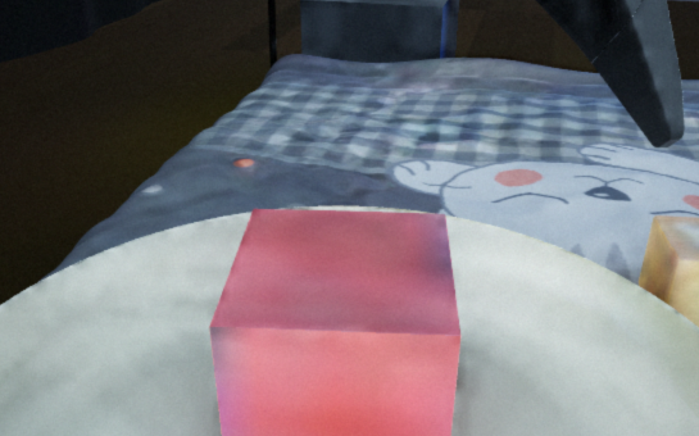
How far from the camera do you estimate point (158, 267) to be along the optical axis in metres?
0.226

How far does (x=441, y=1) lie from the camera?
0.689 m

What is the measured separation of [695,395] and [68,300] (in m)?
0.172

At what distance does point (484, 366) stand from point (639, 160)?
183mm

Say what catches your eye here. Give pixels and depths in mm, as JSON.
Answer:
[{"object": "red cube", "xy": [346, 336], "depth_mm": 139}]

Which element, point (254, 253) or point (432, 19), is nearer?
point (254, 253)

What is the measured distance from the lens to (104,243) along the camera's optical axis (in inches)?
10.65

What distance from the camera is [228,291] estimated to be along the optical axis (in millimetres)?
150

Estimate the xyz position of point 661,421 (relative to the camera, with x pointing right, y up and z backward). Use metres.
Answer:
(0.079, -0.051, -0.179)

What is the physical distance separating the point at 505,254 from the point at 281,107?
0.216 m

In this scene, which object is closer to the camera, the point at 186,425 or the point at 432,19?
the point at 186,425

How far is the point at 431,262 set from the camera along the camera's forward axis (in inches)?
6.32

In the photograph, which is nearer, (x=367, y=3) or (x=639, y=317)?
(x=639, y=317)

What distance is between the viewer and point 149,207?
29.6 centimetres

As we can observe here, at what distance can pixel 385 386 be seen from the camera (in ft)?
0.474

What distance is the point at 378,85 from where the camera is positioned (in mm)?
447

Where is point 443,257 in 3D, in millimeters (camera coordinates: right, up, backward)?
(21, -9, -162)

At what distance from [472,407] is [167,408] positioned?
8.2 cm
